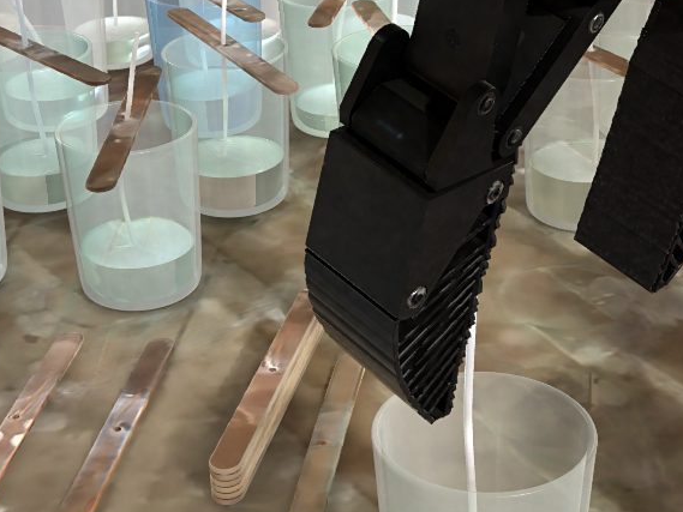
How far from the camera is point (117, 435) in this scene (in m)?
0.506

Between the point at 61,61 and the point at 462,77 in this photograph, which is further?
the point at 61,61

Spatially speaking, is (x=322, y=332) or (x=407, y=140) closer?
(x=407, y=140)

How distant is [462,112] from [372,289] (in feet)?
0.140

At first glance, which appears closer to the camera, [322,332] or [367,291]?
[367,291]

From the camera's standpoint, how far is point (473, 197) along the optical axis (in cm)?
28.2

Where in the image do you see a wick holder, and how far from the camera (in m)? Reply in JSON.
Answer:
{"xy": [293, 329], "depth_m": 0.543}

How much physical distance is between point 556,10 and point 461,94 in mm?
24

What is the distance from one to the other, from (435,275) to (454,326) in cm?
2.5

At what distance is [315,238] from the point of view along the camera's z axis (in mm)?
298

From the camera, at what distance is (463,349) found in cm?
31.8

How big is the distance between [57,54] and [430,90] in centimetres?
39.0

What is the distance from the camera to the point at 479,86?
0.266 meters

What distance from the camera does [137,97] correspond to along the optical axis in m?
0.592

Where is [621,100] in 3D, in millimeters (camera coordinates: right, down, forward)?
(67, -37, 363)

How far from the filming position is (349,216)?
0.945 ft

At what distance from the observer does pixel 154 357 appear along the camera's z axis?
55.0cm

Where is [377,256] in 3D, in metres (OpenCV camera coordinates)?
(0.007, 0.000, 0.286)
